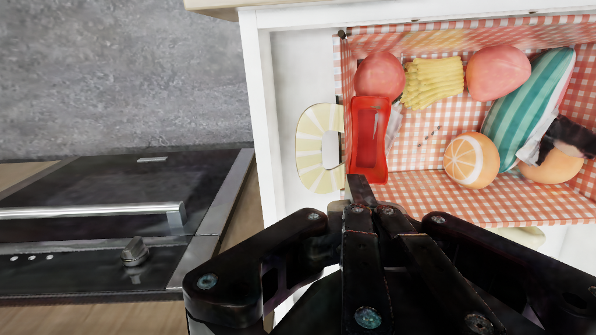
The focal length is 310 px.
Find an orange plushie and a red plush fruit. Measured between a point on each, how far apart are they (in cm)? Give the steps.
Orange plushie: at (466, 156), depth ~ 31.4 cm
Red plush fruit: at (486, 79), depth ~ 28.8 cm
Difference in the image plane ~ 7.1 cm
Depth difference = 31.4 - 28.8 = 2.6 cm
Distance = sqrt(difference in the image plane**2 + depth difference**2) = sqrt(7.1**2 + 2.6**2) = 7.6 cm
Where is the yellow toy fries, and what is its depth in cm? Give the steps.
Location: (425, 73)
Edge pixels: (430, 58), (433, 103)
Apparent size = sqrt((433 - 430)**2 + (103 - 58)**2) = 45 px
Actual size ~ 4.5 cm
Depth = focal length * actual size / apparent size = 310 * 4.5 / 45 = 31.0 cm
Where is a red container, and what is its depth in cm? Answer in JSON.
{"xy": [374, 156], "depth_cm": 33.4}
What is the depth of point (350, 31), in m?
0.228
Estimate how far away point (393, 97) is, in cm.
29.6
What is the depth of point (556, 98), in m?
0.291
